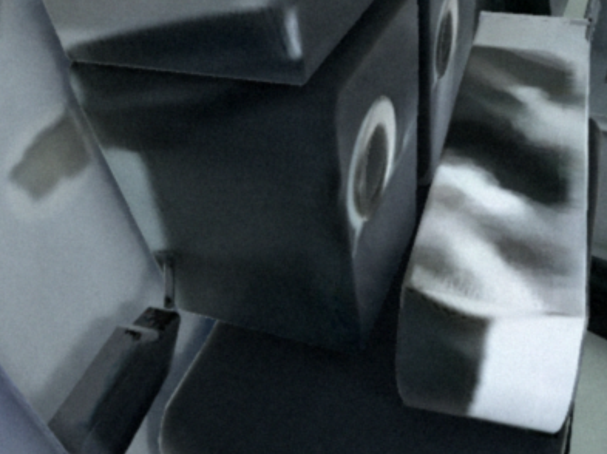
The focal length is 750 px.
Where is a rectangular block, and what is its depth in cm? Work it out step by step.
Pixel: (499, 359)
Edge pixels: (423, 213), (586, 230)
Size in pixels = √((586 − 423)² + (230 − 213)²) = 164 px
Real size ≈ 3.9 cm
Depth = focal length × real size ÷ size in pixels = 750 × 3.9 ÷ 164 = 17.8 cm
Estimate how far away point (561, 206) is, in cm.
18.7
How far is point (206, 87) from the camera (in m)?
0.153
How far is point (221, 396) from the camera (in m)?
0.223
